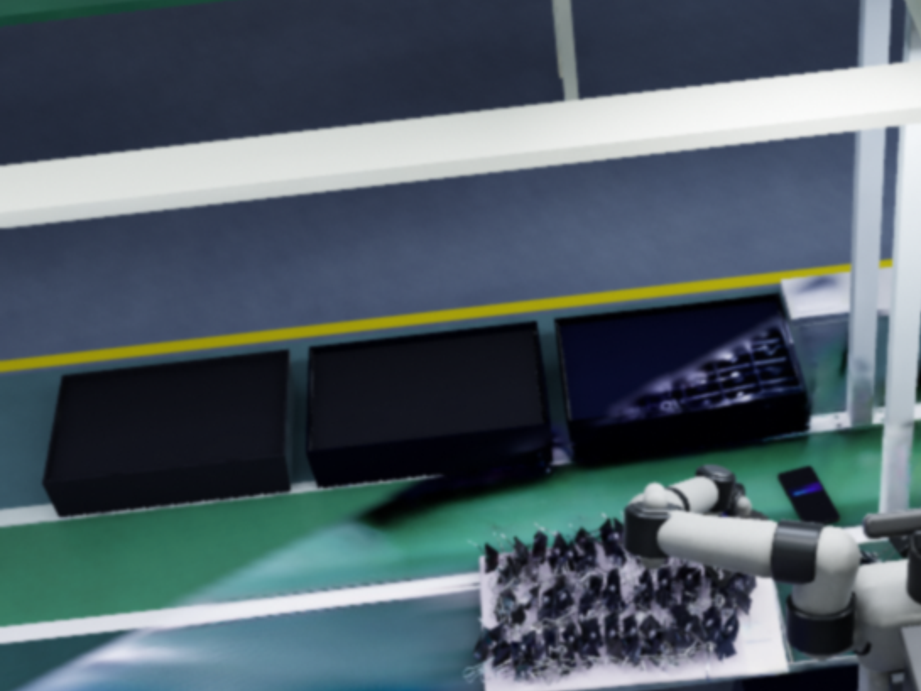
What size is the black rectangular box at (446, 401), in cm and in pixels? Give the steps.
Real size ≈ 47.4 cm
Edge pixels: (307, 418), (547, 390)
Size in pixels = √((547 - 307)² + (418 - 390)²) = 242 px
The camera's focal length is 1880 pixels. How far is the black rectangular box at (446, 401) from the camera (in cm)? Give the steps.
Distance = focal length × real size / size in pixels = 1880 × 47.4 / 242 = 368.2 cm
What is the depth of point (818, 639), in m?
2.572
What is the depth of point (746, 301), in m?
3.701
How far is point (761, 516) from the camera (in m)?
3.095
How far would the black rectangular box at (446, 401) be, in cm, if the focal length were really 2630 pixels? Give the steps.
Distance = focal length × real size / size in pixels = 2630 × 47.4 / 242 = 515.1 cm
